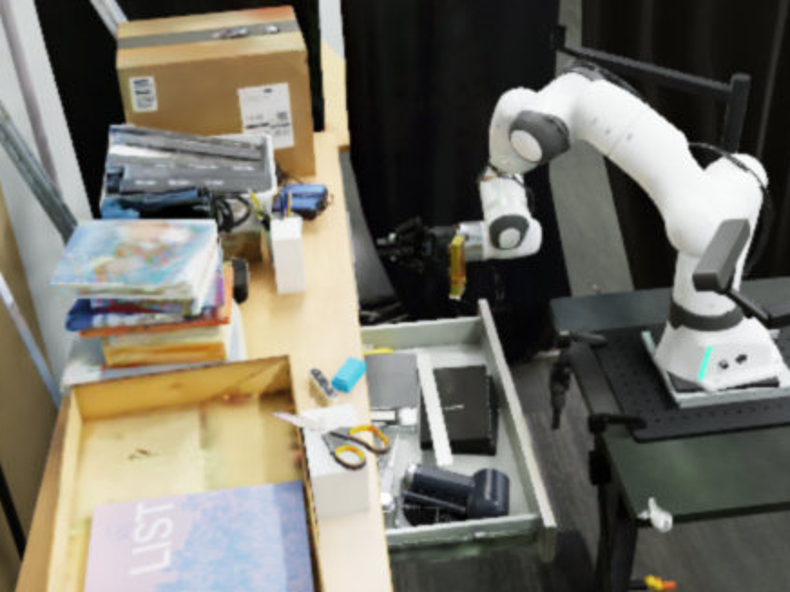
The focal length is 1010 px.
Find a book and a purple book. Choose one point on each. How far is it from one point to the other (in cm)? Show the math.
Book: at (118, 252), depth ≈ 161.8 cm
Purple book: at (221, 551), depth ≈ 139.2 cm
Offset across the image ≈ 45.5 cm
Depth offset = 161.8 - 139.2 = 22.6 cm
Distance = sqrt(offset across the image^2 + depth offset^2) = sqrt(45.5^2 + 22.6^2) = 50.8 cm
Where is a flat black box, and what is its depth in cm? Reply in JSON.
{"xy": [466, 428], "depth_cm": 176.7}
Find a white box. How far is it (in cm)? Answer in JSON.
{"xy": [343, 489], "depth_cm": 143.5}
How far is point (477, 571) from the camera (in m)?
2.534
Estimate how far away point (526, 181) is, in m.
2.899
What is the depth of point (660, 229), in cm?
325.2
